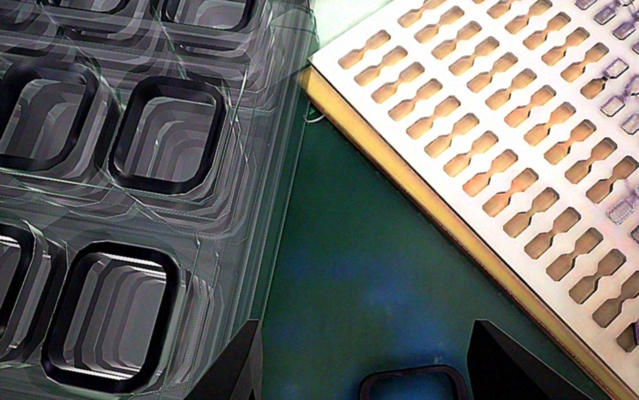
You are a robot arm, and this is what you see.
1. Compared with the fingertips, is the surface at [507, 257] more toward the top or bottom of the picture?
top
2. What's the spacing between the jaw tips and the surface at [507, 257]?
15.1 centimetres
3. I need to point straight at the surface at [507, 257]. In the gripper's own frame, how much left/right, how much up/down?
8.4 centimetres right / 5.9 centimetres down
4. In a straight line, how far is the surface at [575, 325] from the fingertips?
16.3 centimetres
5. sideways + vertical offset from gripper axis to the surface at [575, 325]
11.3 centimetres right / 8.1 centimetres down
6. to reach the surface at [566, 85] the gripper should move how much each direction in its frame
13.1 centimetres right / 0.7 centimetres up / 18.6 centimetres forward
